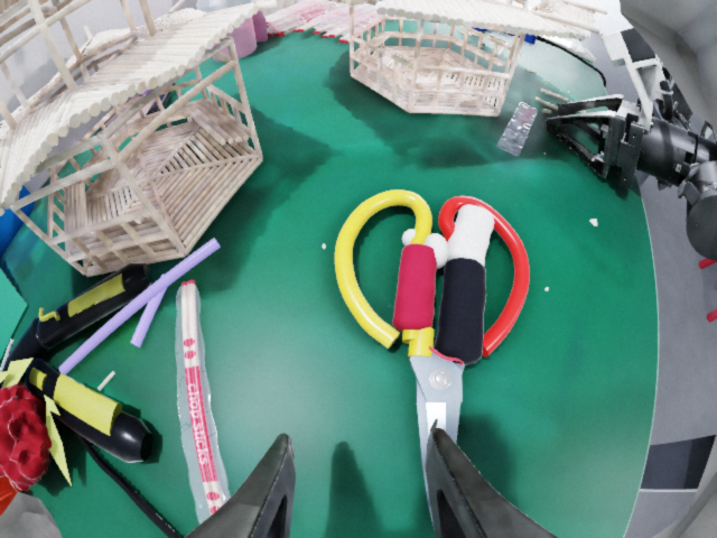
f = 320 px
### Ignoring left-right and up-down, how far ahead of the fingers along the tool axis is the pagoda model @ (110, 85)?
In the gripper's forward direction, the gap from the tips to the pagoda model @ (110, 85) measures 0.055 metres.

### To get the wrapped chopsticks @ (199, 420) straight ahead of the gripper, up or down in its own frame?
In gripper coordinates, the vertical direction toward the wrapped chopsticks @ (199, 420) is down.

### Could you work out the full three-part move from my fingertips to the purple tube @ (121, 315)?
From the current fingertip position, the purple tube @ (121, 315) is reached by moving 0.144 metres to the left, 0.002 metres up and 0.069 metres forward.

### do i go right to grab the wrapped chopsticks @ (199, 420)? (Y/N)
N.

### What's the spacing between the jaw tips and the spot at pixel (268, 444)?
The separation between the fingertips and the spot at pixel (268, 444) measures 0.070 metres.

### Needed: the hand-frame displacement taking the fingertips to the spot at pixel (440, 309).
Your fingertips get to the spot at pixel (440, 309) if you move the hand 0.042 metres to the right, 0.006 metres up and 0.076 metres forward.

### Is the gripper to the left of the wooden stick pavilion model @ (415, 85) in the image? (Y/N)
Y.

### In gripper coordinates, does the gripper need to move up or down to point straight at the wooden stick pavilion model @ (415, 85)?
To aim directly at the wooden stick pavilion model @ (415, 85), the end effector must shift, in its own frame, up.

